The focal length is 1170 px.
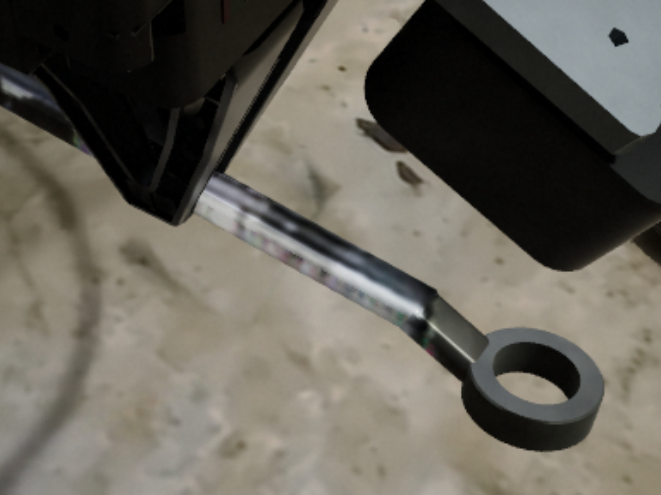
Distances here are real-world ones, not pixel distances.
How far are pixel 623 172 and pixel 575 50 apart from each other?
0.055ft

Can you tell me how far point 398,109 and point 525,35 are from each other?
2.4 cm

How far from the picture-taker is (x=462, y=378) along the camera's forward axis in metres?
0.237

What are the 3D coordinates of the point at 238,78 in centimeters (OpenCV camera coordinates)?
(-1.4, -2.5, 17.3)

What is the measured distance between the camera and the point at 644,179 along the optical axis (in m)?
0.146

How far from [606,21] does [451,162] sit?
0.091ft

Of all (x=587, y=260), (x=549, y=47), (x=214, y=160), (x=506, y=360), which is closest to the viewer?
(x=549, y=47)

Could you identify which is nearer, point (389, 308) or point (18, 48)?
point (18, 48)

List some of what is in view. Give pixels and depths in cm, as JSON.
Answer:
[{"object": "ring spanner", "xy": [398, 287], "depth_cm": 23.8}]

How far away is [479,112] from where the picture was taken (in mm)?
148

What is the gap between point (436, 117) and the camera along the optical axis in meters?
0.153

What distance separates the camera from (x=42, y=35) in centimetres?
14.9

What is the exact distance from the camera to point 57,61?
0.216 m

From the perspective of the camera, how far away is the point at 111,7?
0.460 feet

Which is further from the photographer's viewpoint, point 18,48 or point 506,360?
point 506,360

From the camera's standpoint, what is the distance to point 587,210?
150 millimetres

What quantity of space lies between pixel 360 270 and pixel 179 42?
0.095 meters

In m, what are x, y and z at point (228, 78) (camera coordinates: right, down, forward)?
(-0.015, -0.025, 0.173)
